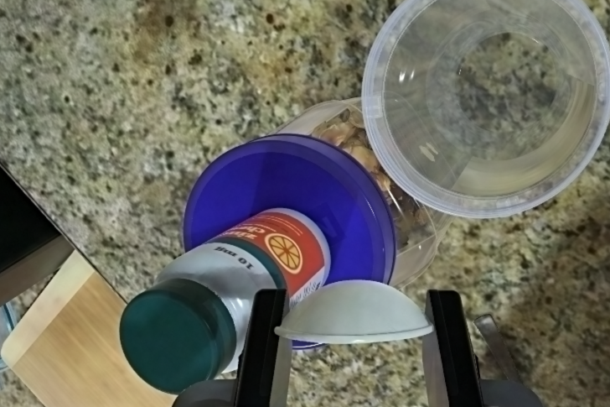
> What's the straight-line gap from fingertip to the colourless cup @ (x=528, y=140) in mm? Number only.
278
> Can you see if the metal spoon @ (x=498, y=349) is left of the fingertips? (yes/no)
no
> Which direction along the image's vertical axis must the gripper shift to point at the metal spoon @ (x=498, y=349)?
down
> Is the metal spoon @ (x=498, y=349) still farther away than 400mm along the line the tool tip is pointing? (yes/no)
no
